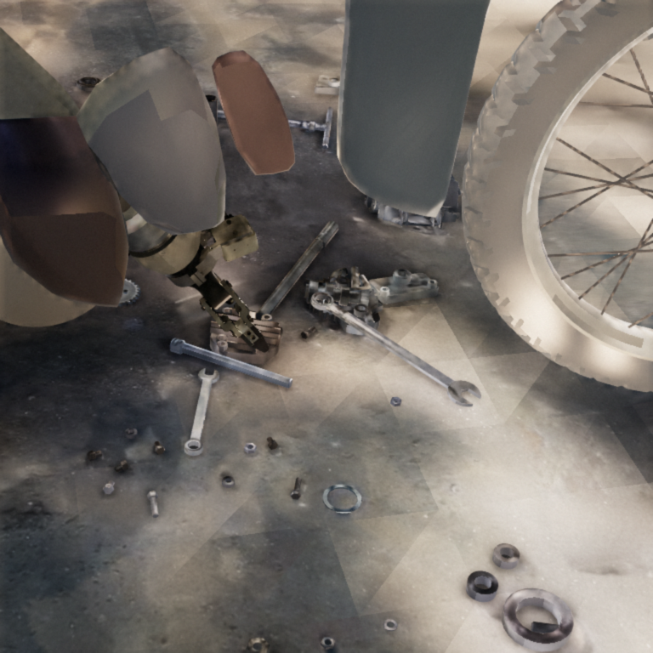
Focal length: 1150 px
What's the distance from my viewpoint to the point at 532,278?

45.2in

Which is more close to camera, the point at 67,289 or the long dark bar at 286,286?

the point at 67,289

Say how far the long dark bar at 286,286 is from the large silver spanner at 344,315.

4.2in

Which object lies further away from the lens, the point at 19,268 or the bushing at 479,596?

the bushing at 479,596

